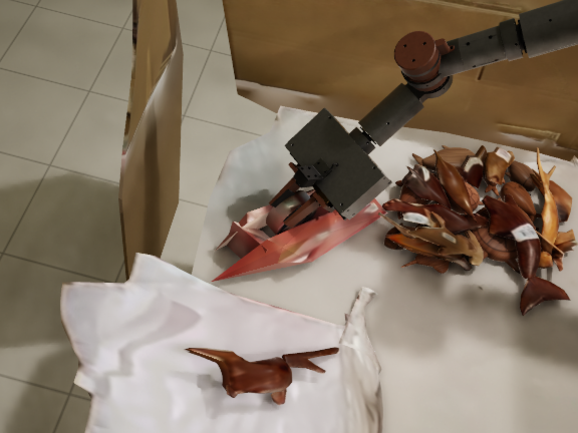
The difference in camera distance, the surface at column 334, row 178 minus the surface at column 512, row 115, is -329 mm.
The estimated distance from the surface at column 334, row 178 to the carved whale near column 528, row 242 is 356 mm.
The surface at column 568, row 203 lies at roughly 1234 mm from the camera.
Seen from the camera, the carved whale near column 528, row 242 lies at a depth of 1126 mm.
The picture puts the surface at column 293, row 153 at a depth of 1030 mm.
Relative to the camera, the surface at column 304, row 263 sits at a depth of 1103 mm.
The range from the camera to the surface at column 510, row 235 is 1139 mm.
